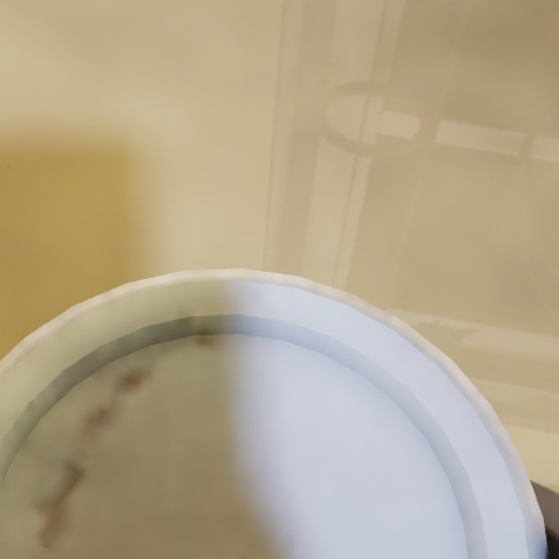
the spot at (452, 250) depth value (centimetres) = 18
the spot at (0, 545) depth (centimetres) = 8
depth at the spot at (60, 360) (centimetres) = 8
